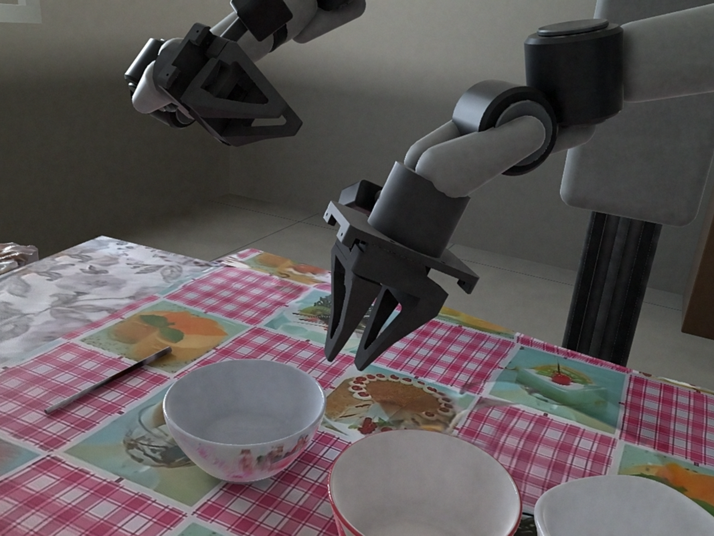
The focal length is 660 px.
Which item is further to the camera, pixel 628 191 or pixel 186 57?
pixel 628 191

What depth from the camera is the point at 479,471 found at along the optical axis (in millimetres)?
420

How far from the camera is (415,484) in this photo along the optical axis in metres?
0.439

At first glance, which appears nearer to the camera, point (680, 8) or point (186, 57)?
point (186, 57)

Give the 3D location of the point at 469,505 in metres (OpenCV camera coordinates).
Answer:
(0.073, 0.154, 0.424)

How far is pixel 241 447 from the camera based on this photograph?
0.425 metres

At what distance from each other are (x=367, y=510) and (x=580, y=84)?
307 mm

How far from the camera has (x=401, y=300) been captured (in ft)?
1.499

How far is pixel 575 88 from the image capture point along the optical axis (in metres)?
0.416

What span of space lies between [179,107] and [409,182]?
0.371m

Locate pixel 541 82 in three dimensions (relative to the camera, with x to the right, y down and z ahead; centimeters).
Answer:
(12.1, -12.2, 42.8)

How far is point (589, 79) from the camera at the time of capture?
16.25 inches

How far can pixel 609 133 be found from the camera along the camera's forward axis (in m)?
0.799

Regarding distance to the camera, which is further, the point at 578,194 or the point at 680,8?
the point at 578,194

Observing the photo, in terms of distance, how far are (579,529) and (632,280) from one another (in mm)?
624

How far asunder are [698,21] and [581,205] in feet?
1.431

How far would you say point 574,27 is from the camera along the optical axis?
414 mm

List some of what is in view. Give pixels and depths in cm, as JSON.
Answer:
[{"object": "thin grey rod", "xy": [130, 370], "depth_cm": 59.4}, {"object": "bowl", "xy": [225, 405], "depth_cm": 52.3}]
